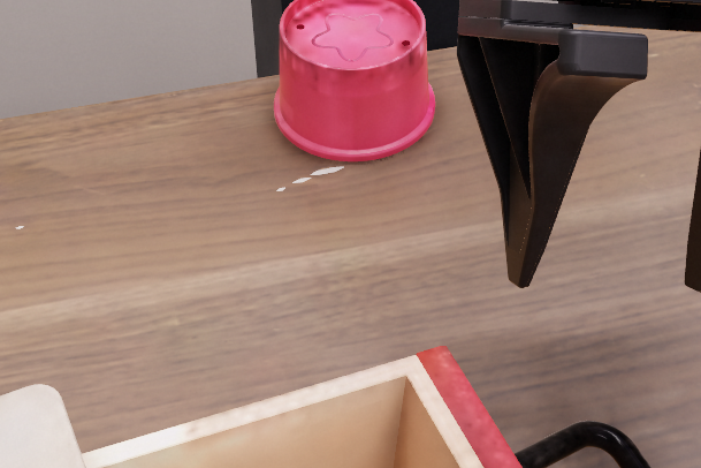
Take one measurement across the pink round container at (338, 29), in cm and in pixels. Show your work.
True size ≈ 6.0 cm
Opposite edges: (279, 71), (428, 71)
Size in the image = 428 - 279 = 149 px
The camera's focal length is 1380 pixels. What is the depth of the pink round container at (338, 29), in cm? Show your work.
Distance from the camera = focal length × true size / size in the image = 1380 × 6.0 / 149 = 55.6 cm
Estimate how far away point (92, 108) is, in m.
0.583
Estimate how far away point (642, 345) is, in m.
0.487
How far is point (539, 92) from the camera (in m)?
0.343
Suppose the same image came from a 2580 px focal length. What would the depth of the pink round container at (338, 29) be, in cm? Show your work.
Distance from the camera = focal length × true size / size in the image = 2580 × 6.0 / 149 = 103.9 cm
